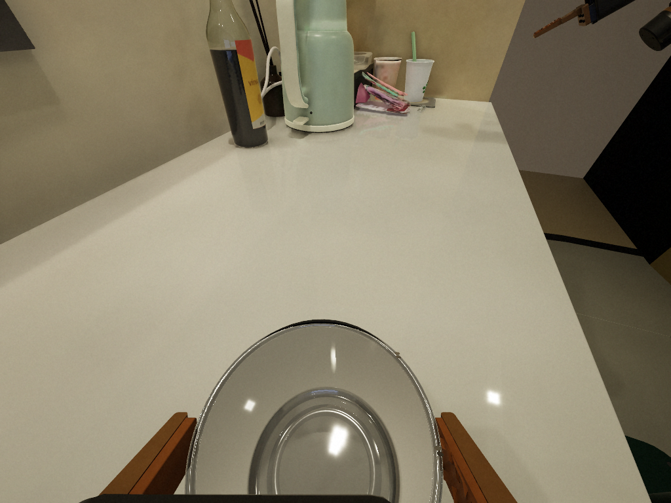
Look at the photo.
the white paper cup at (415, 82) compared to the mint green kettle at (305, 70), nearer ... the mint green kettle
camera-to-dark sauce bottle at (242, 122) distance ... 44 centimeters
direct distance the white paper cup at (415, 82)–the dark sauce bottle at (242, 122) ... 51 centimeters
closest between the spot at pixel (464, 448) and the spot at pixel (66, 388) ... the spot at pixel (464, 448)
the spot at pixel (388, 308) distance to camera ... 21 centimeters
dist the spot at pixel (66, 388) to the spot at pixel (388, 308) ... 23 centimeters
closest to lens, the spot at pixel (634, 464) or the spot at pixel (264, 143) ... the spot at pixel (634, 464)
